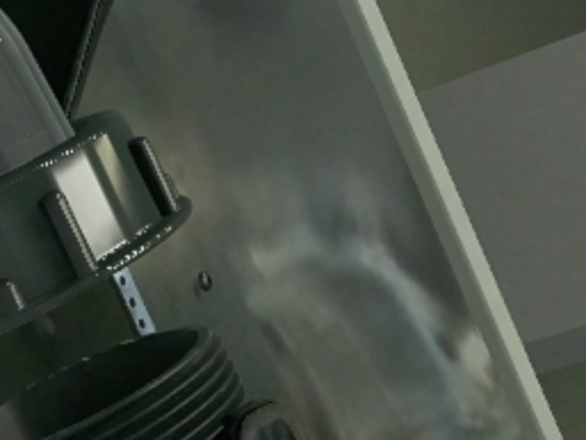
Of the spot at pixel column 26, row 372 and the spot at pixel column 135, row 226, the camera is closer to the spot at pixel column 135, row 226.
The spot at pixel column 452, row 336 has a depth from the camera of 101 cm.
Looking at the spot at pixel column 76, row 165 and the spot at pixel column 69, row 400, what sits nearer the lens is the spot at pixel column 76, row 165.
